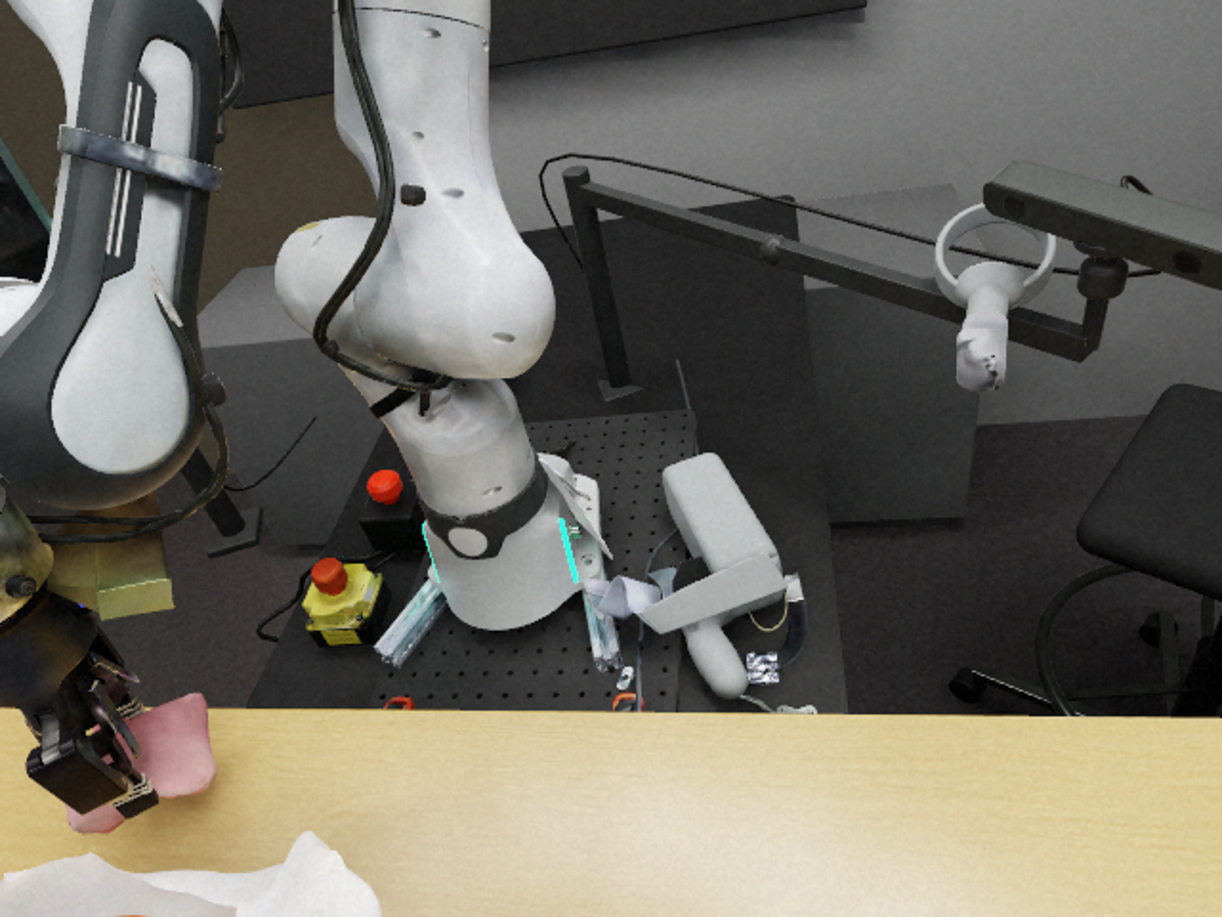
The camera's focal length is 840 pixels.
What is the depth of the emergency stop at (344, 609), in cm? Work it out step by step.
Real span ≈ 8.9 cm
Edge pixels: (334, 645), (357, 563)
Apparent span = √((357 - 334)² + (645 - 563)²) = 85 px
Depth = focal length × real span / apparent span = 840 × 8.9 / 85 = 88.0 cm
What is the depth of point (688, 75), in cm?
182.0
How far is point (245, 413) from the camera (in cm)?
203.8
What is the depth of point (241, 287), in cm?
215.5
